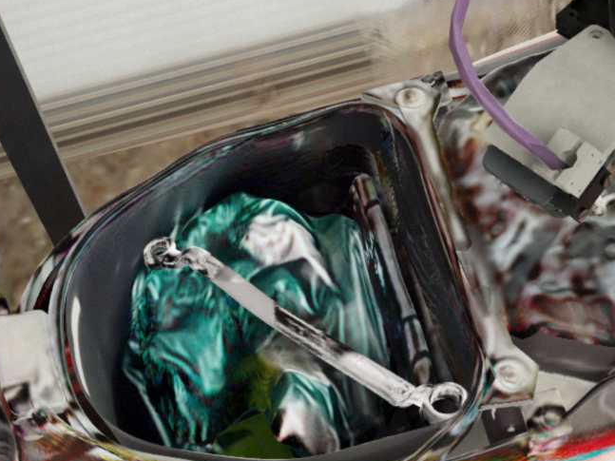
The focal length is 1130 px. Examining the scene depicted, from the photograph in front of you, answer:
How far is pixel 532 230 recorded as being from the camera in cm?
62.6

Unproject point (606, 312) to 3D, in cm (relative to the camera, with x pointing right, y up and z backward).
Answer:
(15.5, -4.2, -58.5)

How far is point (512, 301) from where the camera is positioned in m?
0.605

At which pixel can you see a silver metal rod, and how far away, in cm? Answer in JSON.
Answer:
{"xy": [220, 271], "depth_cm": 66.6}

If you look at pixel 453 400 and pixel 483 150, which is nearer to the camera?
pixel 453 400

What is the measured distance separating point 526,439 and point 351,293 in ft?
0.446

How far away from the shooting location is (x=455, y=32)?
0.429 meters

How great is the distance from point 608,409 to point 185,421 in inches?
10.68

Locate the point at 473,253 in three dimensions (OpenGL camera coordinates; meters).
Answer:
(0.093, -0.013, -0.628)

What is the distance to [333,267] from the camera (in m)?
0.673

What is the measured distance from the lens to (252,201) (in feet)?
2.332

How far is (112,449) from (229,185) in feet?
0.657

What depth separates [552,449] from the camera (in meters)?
0.590

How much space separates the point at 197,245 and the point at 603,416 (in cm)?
27.9

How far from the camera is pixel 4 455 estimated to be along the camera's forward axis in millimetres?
592

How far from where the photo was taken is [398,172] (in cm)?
68.8

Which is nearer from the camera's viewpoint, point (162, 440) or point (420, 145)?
point (420, 145)
